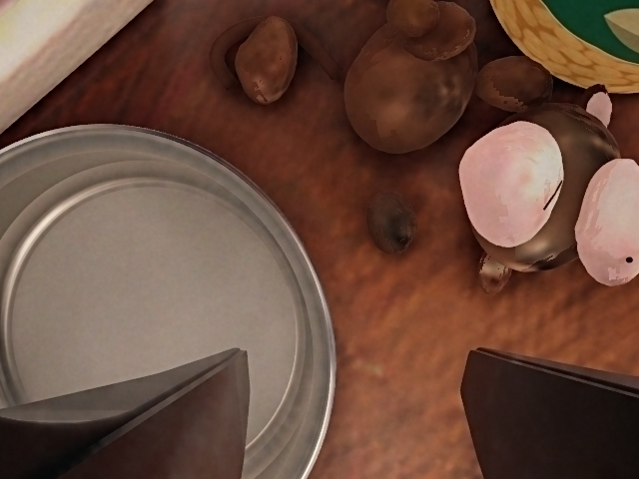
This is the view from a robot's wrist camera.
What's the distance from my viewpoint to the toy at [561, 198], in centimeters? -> Approximately 11.7 cm.
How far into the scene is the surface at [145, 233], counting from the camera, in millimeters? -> Approximately 151 mm.
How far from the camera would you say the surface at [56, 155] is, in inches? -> Close to 4.9 in.
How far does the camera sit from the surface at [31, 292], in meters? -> Somewhere near 0.154 m.
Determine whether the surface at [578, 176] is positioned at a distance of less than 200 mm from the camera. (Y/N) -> Y
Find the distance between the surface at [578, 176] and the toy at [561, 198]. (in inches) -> The distance is about 0.2 in.
